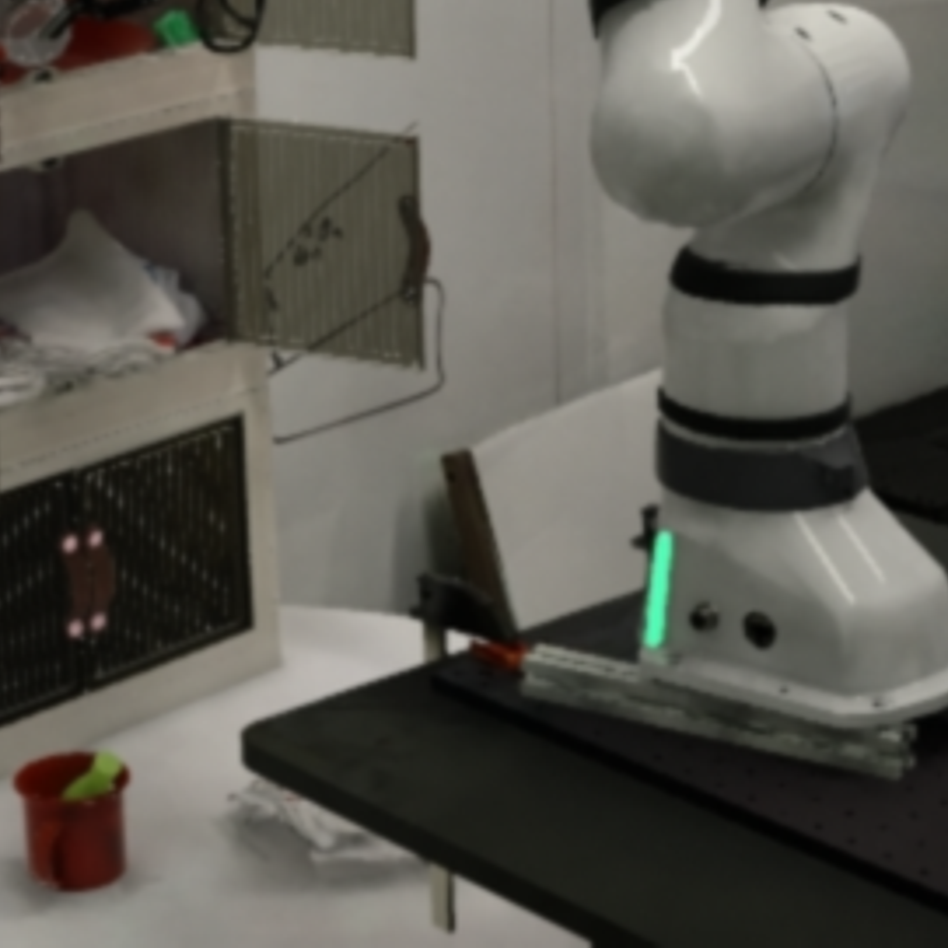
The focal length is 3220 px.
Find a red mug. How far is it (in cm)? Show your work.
Location: (89, 834)
Edges: (24, 822), (125, 822)
Size in pixels = 125 - 24 = 101 px
Actual size ≈ 7.9 cm
Depth = focal length · actual size / size in pixels = 3220 · 7.9 / 101 = 251.9 cm
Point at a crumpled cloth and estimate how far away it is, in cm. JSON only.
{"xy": [92, 295], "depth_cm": 284.2}
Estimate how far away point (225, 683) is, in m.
2.873
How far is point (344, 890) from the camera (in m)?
2.485
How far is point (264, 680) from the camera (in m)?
2.890
